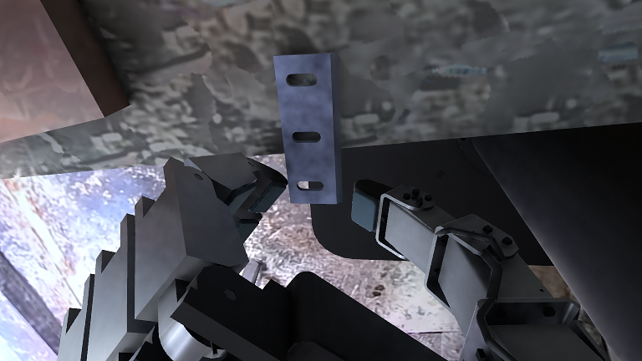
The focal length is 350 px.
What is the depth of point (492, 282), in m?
0.130
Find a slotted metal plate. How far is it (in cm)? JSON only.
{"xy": [318, 165], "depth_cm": 20.2}
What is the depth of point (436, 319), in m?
1.284
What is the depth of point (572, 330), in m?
0.128
